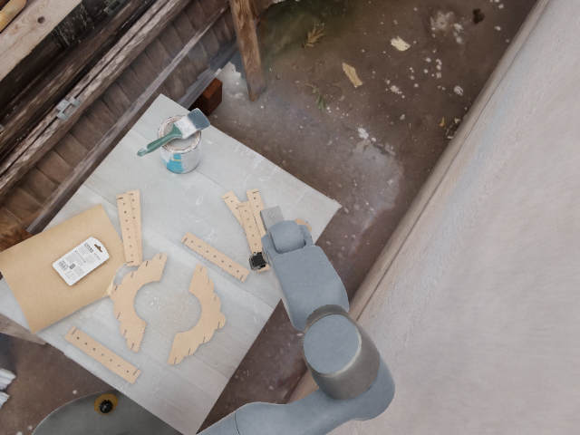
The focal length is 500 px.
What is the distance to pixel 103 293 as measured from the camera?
4.036ft

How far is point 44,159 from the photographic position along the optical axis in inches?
61.34

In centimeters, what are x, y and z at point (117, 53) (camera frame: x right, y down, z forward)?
(-56.5, -53.5, 162.3)

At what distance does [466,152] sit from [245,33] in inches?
39.22

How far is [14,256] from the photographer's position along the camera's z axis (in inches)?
47.88

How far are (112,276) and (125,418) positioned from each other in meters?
0.58

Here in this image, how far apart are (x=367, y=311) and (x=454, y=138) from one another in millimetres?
1067

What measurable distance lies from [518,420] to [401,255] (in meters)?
1.16

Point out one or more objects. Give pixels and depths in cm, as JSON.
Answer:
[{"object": "brown holed strip", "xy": [136, 214], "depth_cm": 130.8}, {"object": "large tan paper sheet", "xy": [35, 268], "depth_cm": 123.0}]

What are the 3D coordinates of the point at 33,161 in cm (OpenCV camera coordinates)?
(-77.0, -16.7, 148.6)

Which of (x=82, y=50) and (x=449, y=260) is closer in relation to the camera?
(x=449, y=260)

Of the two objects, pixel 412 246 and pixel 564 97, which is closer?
pixel 564 97

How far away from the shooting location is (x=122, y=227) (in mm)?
1289

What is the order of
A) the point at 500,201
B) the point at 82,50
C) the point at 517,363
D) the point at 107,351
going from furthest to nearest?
the point at 82,50 > the point at 107,351 > the point at 500,201 > the point at 517,363

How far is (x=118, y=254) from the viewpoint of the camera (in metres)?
1.27

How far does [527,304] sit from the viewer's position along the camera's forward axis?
69.6 centimetres

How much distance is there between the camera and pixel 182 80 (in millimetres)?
1942

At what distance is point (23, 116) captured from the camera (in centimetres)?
145.3
